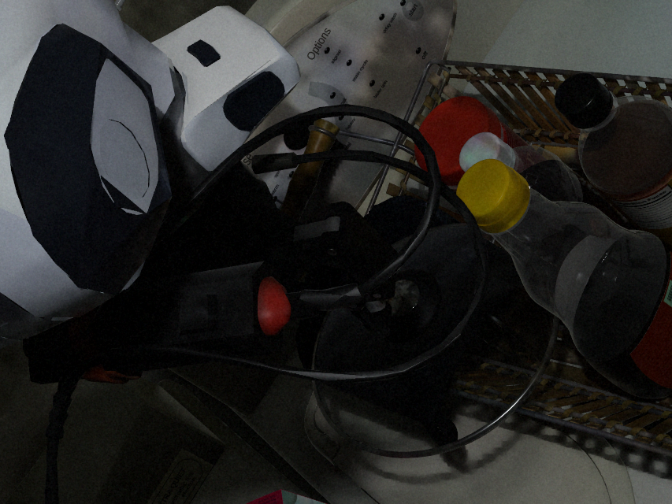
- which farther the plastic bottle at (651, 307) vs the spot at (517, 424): The spot at (517, 424)
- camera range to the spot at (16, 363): 141 cm
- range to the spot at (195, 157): 59 cm
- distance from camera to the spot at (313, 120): 58 cm
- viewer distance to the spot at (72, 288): 47 cm
